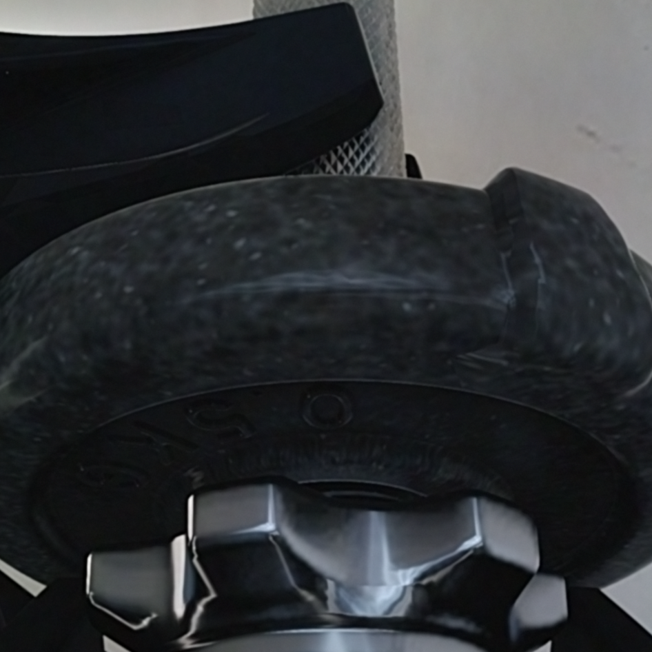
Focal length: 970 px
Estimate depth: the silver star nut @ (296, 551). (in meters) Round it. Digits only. 0.09
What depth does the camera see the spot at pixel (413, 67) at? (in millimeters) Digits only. 377
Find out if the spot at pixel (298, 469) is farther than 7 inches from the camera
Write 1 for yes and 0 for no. 0
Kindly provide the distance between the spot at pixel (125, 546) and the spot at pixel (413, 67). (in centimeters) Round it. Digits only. 30
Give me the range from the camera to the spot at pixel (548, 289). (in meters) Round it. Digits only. 0.08
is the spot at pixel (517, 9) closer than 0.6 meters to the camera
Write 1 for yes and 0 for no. 1
